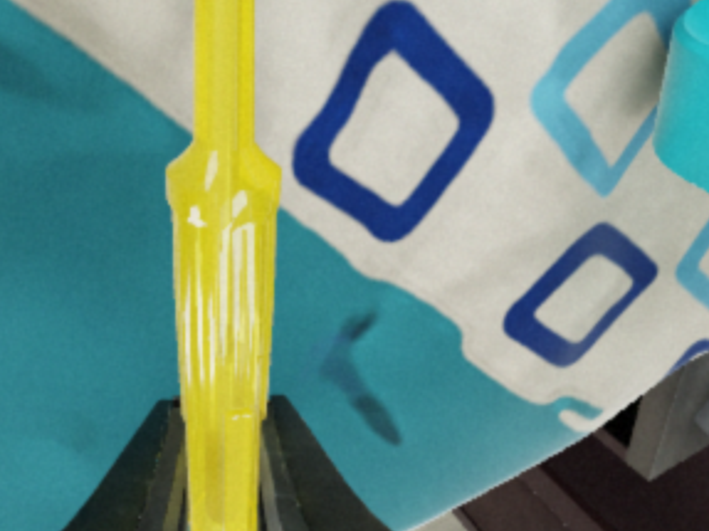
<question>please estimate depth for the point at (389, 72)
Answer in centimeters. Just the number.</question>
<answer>11.9</answer>
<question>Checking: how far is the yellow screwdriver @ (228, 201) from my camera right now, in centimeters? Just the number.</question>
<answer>6.0</answer>
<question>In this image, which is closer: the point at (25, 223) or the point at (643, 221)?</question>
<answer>point at (25, 223)</answer>
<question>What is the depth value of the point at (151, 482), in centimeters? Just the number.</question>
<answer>6.4</answer>
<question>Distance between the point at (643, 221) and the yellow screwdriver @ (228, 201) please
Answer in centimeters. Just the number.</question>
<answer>17.4</answer>
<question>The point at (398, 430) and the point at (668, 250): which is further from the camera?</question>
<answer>point at (668, 250)</answer>
